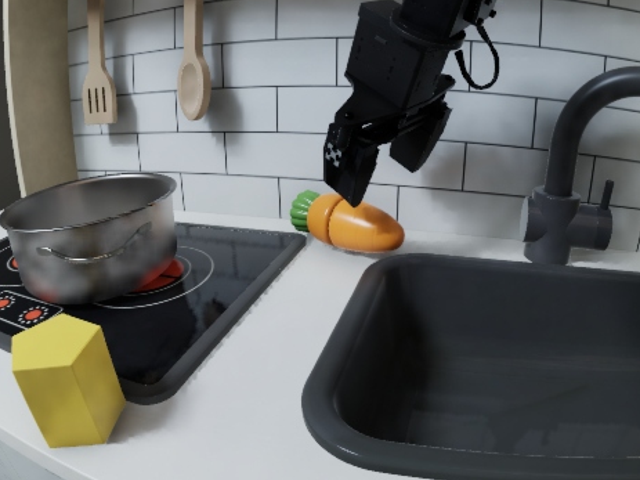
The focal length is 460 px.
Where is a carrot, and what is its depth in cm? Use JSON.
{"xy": [380, 227], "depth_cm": 28.6}
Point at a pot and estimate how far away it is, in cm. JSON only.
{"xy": [91, 215], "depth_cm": 29.9}
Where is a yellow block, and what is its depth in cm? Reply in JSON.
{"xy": [49, 367], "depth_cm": 12.2}
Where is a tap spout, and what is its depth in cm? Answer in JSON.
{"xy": [563, 180], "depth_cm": 27.8}
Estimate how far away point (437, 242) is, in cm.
33.3
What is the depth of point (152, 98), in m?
0.36
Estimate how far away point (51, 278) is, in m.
0.21
